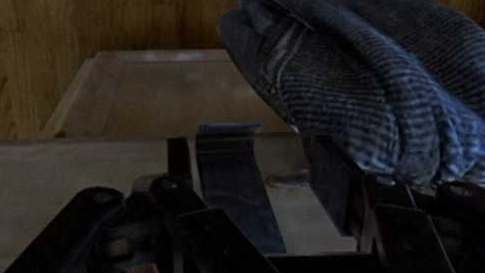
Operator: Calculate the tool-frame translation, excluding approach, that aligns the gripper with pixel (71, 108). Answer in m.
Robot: 0.159 m left / 0.093 m down.
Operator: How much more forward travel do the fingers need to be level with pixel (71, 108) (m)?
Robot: About 0.371 m.
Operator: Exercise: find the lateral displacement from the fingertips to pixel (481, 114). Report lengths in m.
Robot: 0.108 m right.
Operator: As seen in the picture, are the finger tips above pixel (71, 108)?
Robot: No.
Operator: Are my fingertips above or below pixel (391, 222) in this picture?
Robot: Above.
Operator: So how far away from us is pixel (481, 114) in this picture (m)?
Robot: About 0.188 m.
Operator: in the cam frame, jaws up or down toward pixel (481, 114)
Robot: Up.
